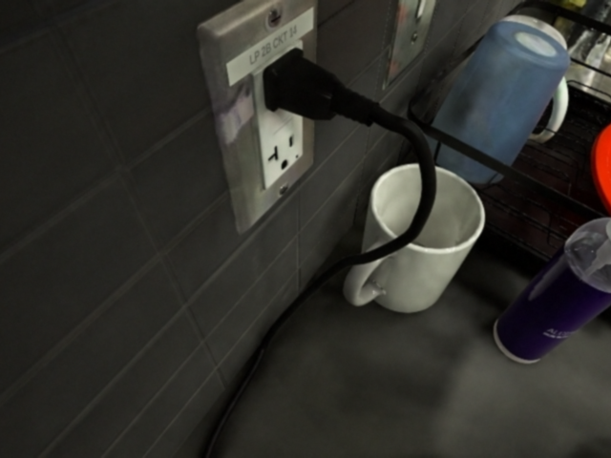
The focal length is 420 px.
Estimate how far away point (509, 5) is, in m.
0.635
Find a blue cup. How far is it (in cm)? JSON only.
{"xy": [501, 119], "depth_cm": 35.1}
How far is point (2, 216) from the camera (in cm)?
10.8
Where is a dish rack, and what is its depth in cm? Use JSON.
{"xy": [578, 207], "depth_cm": 30.6}
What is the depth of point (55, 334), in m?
0.143
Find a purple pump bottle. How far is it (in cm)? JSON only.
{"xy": [561, 284], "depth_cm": 27.5}
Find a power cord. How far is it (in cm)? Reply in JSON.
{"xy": [391, 125], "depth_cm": 16.0}
